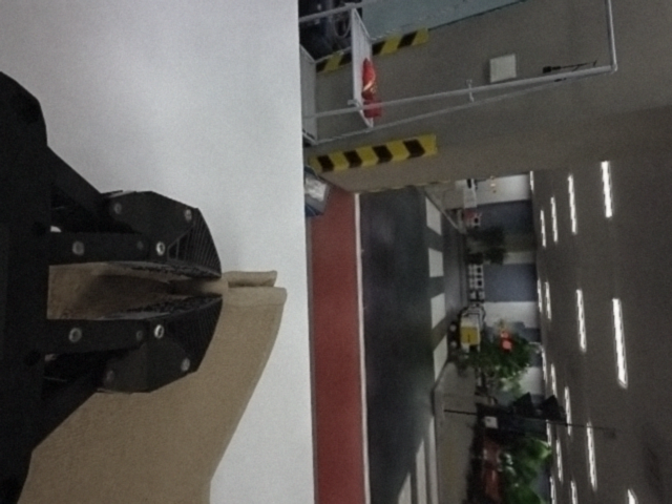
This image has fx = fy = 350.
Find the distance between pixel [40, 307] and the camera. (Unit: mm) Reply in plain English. From where the picture was taken, pixel [40, 307] is about 68 millimeters away.
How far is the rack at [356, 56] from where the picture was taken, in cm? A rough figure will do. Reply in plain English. The rack at [356, 56] lies at roughly 183 centimeters from the camera.
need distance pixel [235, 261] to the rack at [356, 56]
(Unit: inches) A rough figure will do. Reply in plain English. The segment joining pixel [235, 261] and the rack at [356, 56] has a length of 70 inches.
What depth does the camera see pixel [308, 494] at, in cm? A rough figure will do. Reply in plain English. Pixel [308, 494] lies at roughly 50 centimeters from the camera.
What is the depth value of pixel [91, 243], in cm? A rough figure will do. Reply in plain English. Along the camera's viewing axis, pixel [91, 243] is 10 centimeters out.
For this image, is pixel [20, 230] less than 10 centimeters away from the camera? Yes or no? Yes
